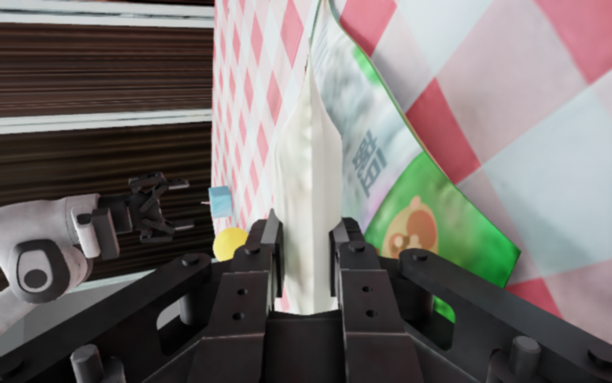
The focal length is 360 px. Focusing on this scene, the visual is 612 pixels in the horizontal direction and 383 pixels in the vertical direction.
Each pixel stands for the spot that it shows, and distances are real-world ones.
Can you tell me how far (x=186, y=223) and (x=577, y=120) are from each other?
2.379 ft

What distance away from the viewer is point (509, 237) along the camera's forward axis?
0.389ft

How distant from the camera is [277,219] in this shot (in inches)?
5.61

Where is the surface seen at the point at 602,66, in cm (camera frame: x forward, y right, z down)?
(8.7, 7.3, -3.1)

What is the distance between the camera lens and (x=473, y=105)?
12.5 cm

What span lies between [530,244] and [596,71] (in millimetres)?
52

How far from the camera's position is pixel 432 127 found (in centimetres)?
14.6

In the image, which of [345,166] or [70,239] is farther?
[70,239]

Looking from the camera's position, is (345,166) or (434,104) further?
(345,166)

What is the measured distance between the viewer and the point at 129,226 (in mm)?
664

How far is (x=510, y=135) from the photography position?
0.113 metres

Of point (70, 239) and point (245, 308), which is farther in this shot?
point (70, 239)

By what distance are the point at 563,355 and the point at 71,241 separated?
2.406 ft

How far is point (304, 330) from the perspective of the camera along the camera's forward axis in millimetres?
81

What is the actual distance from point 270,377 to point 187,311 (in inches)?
1.95

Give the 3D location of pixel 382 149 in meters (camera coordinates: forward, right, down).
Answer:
(0.146, 0.032, -0.017)

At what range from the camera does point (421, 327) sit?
10.8 cm
